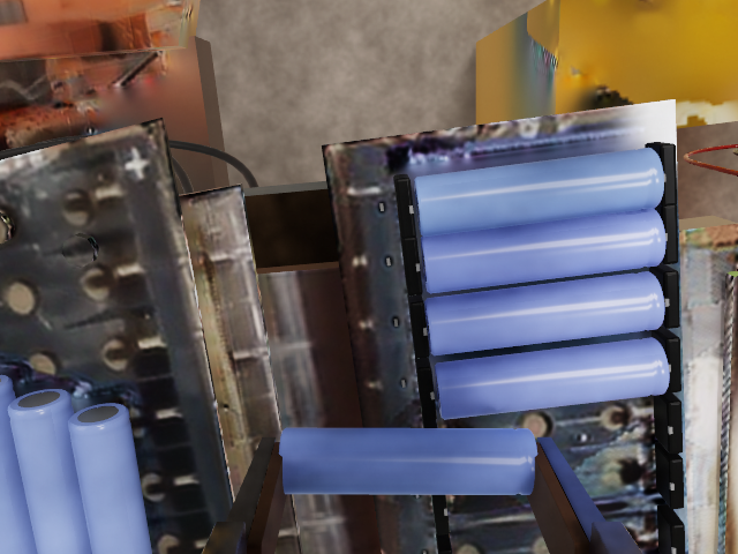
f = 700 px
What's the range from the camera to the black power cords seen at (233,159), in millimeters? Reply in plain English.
From the lens, the black power cords seen at (233,159) is about 485 mm away.

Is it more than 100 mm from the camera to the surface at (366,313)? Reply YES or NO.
YES

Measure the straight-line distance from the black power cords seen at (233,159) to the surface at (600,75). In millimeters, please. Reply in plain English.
A string stretched from the black power cords seen at (233,159) to the surface at (600,75) would measure 279 mm.

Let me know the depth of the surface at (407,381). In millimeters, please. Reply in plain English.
The range from the camera to the surface at (407,381) is 225 mm.

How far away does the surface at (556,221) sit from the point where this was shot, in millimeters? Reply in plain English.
Looking through the camera, the surface at (556,221) is about 201 mm away.

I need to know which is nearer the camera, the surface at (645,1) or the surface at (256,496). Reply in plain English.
In this photo, of the surface at (645,1) and the surface at (256,496), the one closer to the camera is the surface at (256,496).

